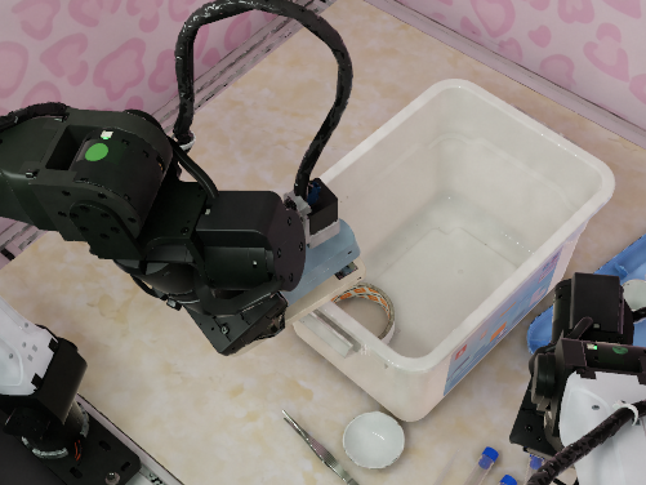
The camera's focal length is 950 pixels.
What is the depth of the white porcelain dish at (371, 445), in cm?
99.7
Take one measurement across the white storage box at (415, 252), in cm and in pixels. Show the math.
Real size ≈ 34.5 cm
Edges: (317, 351), (545, 123)
Size in pixels = √((545 − 317)² + (351 − 123)²) = 322 px
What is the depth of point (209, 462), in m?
1.01
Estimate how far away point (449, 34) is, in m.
1.37
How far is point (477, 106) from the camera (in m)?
1.06
